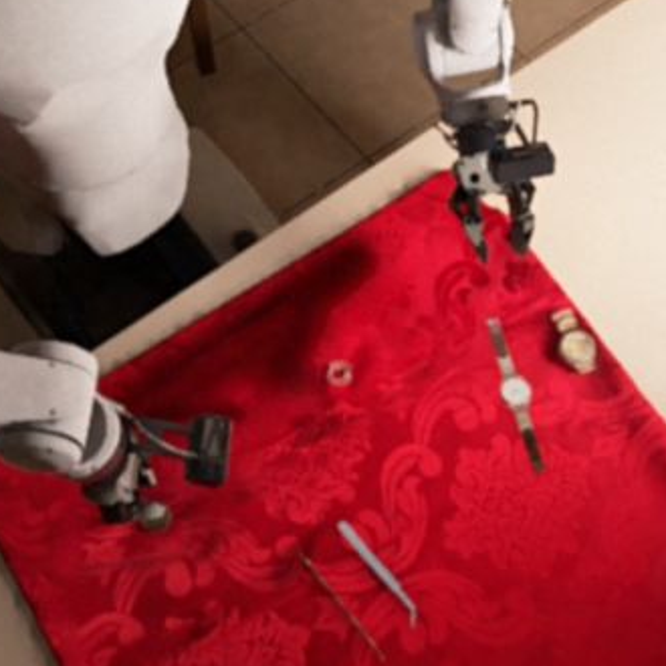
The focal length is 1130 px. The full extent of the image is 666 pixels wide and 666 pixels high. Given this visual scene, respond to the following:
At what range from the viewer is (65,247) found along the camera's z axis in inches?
74.35

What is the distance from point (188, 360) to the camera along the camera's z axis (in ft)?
4.535

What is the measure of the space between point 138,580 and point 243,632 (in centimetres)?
13.2

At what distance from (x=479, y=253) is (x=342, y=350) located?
0.221m

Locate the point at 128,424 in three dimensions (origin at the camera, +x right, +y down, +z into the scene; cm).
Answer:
(-19.6, 8.9, 110.0)

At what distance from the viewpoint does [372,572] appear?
4.149ft

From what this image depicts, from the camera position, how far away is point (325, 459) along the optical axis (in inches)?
52.12

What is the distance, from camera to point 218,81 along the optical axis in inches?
99.87

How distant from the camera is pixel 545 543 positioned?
1277 mm

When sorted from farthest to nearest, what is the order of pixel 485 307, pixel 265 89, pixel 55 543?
pixel 265 89 → pixel 485 307 → pixel 55 543

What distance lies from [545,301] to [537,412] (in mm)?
149

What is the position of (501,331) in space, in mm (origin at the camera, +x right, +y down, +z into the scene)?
(210, -1, 1390)

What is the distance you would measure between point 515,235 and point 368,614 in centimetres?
45.7

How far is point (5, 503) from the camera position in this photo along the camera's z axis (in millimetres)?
1305

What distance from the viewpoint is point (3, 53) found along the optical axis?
988 mm

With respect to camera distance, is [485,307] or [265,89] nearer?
[485,307]
